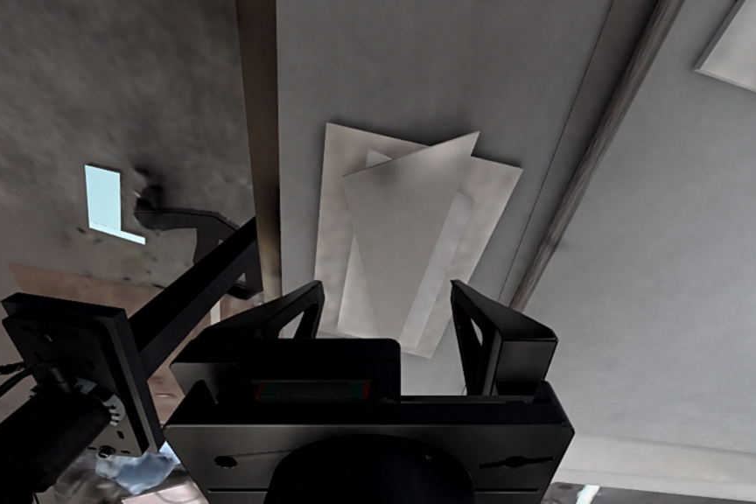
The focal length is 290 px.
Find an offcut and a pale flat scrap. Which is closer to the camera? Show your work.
Offcut: pixel (381, 219), depth ≈ 18.8 cm
Pale flat scrap: pixel (100, 206), depth ≈ 116.8 cm
Compare the depths: 18.8 < 116.8
Closer to the camera: offcut
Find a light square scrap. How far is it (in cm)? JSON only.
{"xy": [740, 59], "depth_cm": 13.8}
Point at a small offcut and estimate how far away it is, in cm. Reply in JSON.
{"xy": [458, 206], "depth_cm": 18.9}
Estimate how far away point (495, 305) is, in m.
0.119
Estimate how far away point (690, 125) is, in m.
0.156
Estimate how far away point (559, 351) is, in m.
0.239
